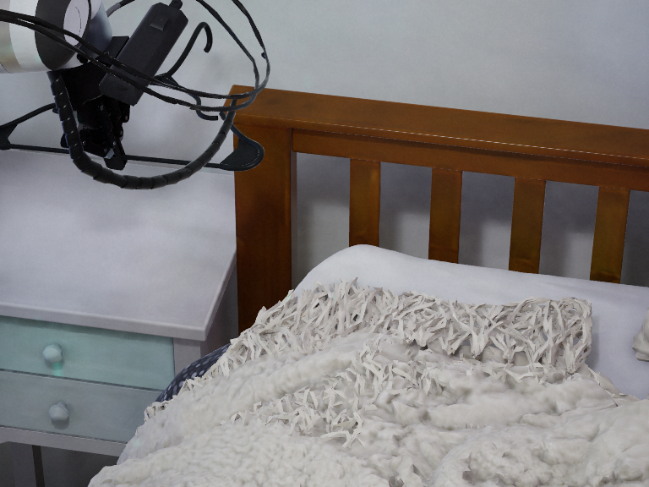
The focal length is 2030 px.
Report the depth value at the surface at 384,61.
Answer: 2.54 meters.
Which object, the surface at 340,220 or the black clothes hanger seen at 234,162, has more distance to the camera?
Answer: The surface at 340,220.
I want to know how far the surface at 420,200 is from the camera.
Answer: 2.65 meters.
